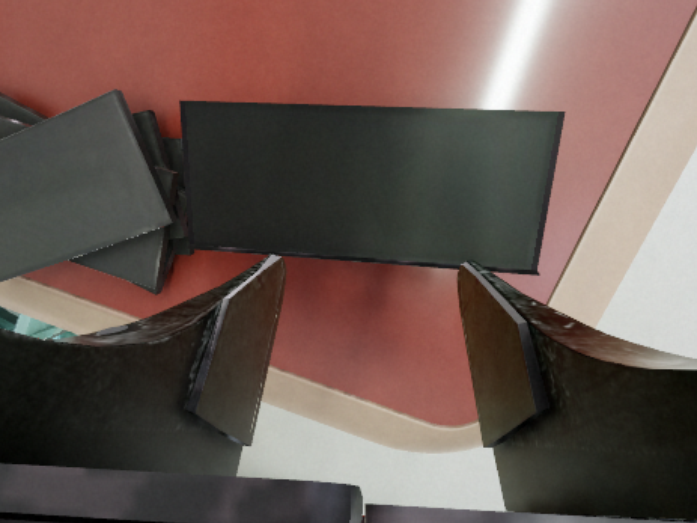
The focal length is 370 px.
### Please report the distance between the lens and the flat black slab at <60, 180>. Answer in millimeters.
246 millimeters or so.

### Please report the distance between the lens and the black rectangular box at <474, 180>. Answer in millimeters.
168 millimeters or so.

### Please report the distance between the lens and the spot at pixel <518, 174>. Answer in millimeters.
165 millimeters or so.

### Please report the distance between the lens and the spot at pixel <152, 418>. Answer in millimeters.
70 millimeters or so.

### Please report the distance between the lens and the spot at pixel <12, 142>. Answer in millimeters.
246 millimeters or so.

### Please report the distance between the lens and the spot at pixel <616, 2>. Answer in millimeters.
216 millimeters or so.

